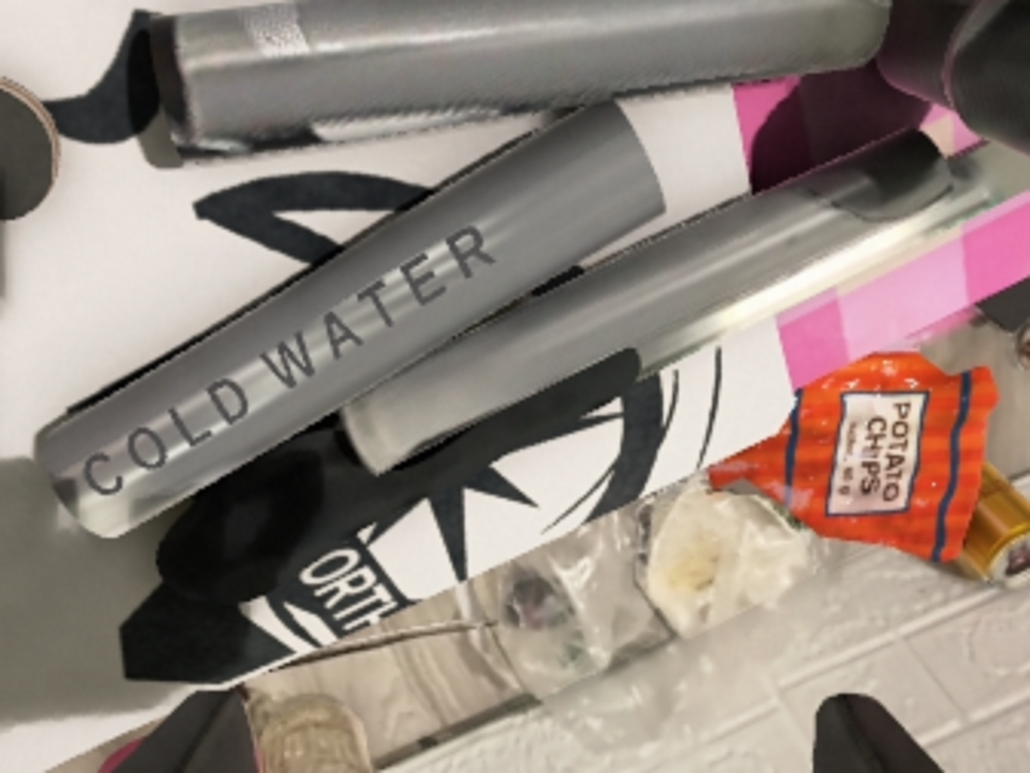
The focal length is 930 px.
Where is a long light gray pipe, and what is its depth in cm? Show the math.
Pixel: (689, 288)
Endpoints: (348, 436), (941, 155)
Span in the image = √((941 − 348)² + (436 − 155)²) = 656 px
Actual span ≈ 15.6 cm
Depth = focal length × actual span ÷ span in the image = 930 × 15.6 ÷ 656 = 22.1 cm
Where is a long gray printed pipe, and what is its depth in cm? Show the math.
Pixel: (126, 478)
Endpoints: (58, 497), (644, 147)
Span in the image = √((644 − 58)² + (497 − 147)²) = 683 px
Actual span ≈ 14.9 cm
Depth = focal length × actual span ÷ span in the image = 930 × 14.9 ÷ 683 = 20.3 cm
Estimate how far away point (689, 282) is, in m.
0.222
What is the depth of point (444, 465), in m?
0.249
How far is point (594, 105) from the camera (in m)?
0.200
